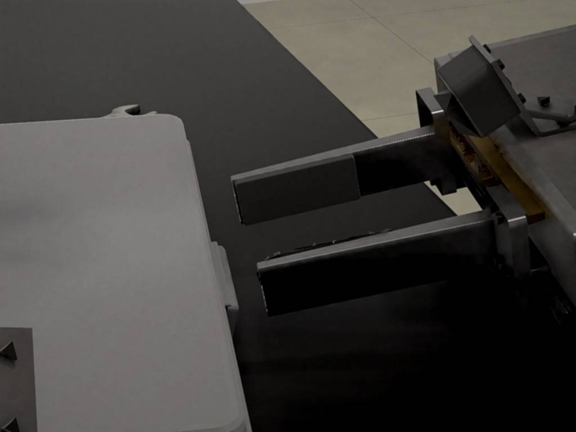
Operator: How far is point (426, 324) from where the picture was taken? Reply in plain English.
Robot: The distance between the lens and point (426, 324) is 476 millimetres.
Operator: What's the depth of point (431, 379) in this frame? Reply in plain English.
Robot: Relative to the camera, point (431, 379) sits at a depth of 444 millimetres.
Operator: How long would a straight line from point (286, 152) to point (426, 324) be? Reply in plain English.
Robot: In the real scene, point (286, 152) and point (426, 324) are separated by 167 millimetres, point to point.
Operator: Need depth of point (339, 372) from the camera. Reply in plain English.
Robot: Point (339, 372) appears at a camera distance of 448 millimetres.
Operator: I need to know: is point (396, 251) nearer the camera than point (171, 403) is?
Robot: nope
